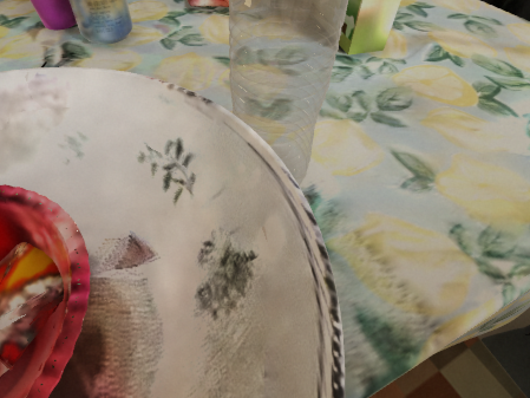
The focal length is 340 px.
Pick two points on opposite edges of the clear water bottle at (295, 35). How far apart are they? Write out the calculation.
Physical size ≈ 6.0 cm
Edges: (229, 21), (338, 44)
Size in the image = √((338 − 229)² + (44 − 21)²) = 111 px
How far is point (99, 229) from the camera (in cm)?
23.8
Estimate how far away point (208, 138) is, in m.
0.227
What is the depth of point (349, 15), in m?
0.393
